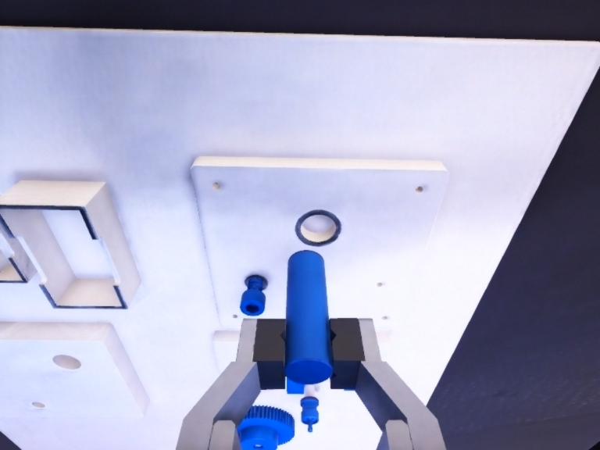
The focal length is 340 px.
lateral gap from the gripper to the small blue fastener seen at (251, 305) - 0.03 meters to the left.
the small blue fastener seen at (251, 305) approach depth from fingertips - 0.04 meters.
